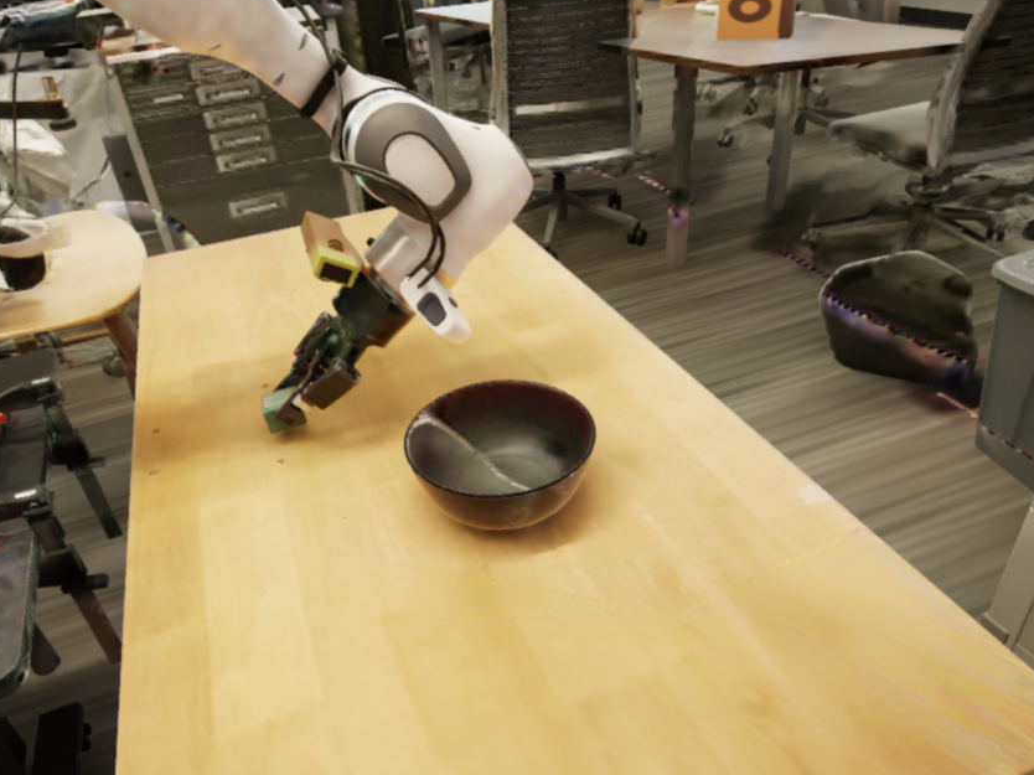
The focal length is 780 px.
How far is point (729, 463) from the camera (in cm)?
72.4
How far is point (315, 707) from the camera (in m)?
0.549
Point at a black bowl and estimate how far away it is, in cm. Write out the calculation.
Location: (512, 460)
Endpoints: (405, 454), (591, 454)
Span in the image = 591 - 405 = 186 px
True span ≈ 16.5 cm
Distance = focal length × true span / span in the image = 780 × 16.5 / 186 = 69.2 cm
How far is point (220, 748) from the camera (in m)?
0.530
